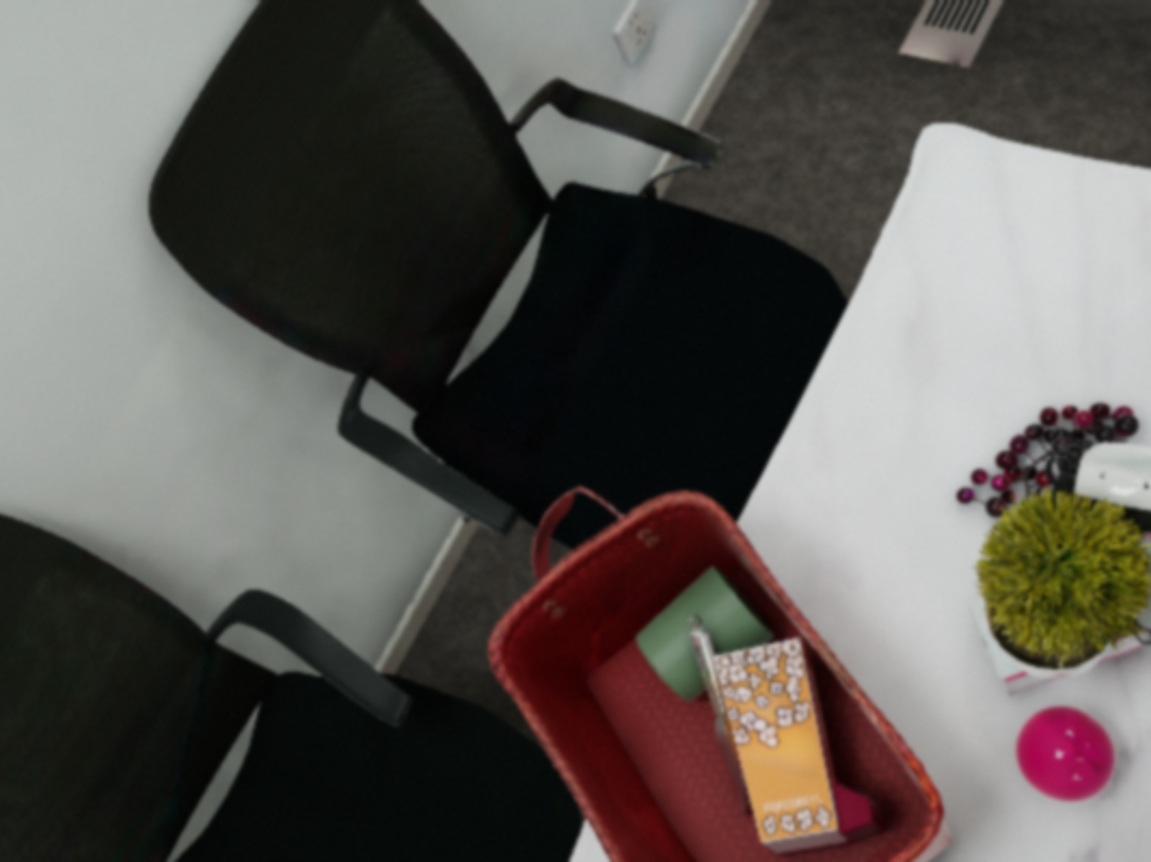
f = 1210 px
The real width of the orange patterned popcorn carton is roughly 0.079 meters.
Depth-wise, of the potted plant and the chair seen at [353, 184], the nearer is the potted plant.
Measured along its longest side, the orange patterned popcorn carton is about 0.177 meters.
